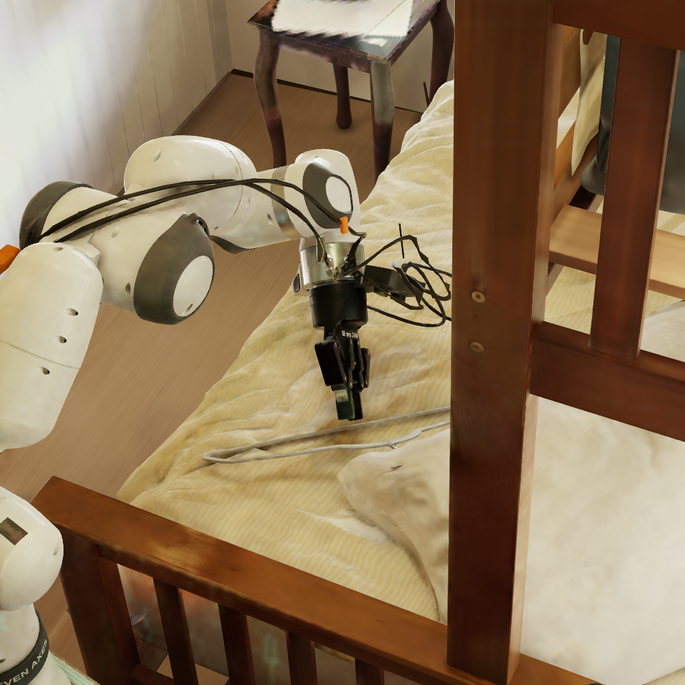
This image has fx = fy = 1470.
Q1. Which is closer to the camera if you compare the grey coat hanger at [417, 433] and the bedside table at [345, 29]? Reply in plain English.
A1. For the grey coat hanger at [417, 433] versus the bedside table at [345, 29], closer to the camera is the grey coat hanger.

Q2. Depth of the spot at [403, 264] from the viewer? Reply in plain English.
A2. In camera coordinates, the spot at [403, 264] has a depth of 1.92 m.

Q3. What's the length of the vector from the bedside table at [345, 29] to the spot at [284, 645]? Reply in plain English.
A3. distance from the bedside table at [345, 29] to the spot at [284, 645] is roughly 1.82 m

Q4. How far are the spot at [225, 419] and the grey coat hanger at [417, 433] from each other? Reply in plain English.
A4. The estimated distance from the grey coat hanger at [417, 433] to the spot at [225, 419] is 0.29 m.

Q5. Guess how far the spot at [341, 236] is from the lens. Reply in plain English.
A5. The spot at [341, 236] lies at roughly 1.93 m from the camera.

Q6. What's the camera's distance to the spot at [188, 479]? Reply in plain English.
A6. In camera coordinates, the spot at [188, 479] has a depth of 1.97 m.

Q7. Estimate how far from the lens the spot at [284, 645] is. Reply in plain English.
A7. Measured from the camera, the spot at [284, 645] is 1.92 m away.

